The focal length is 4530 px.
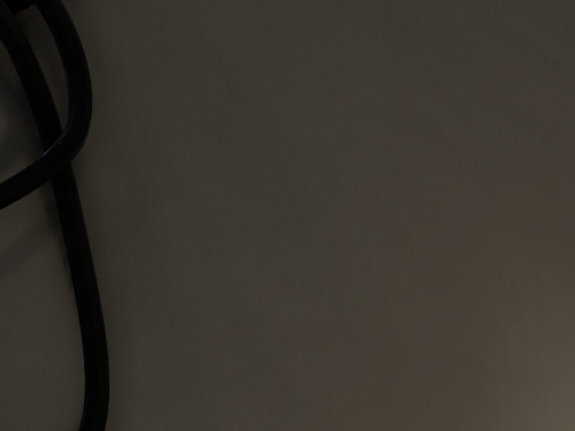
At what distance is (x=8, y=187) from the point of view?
529 millimetres

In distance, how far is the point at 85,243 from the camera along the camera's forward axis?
549 mm

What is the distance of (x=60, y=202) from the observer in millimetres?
551

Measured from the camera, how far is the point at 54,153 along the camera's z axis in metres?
0.535

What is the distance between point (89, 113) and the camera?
1.793 ft

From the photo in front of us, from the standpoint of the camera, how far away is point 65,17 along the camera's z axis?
55.8 centimetres
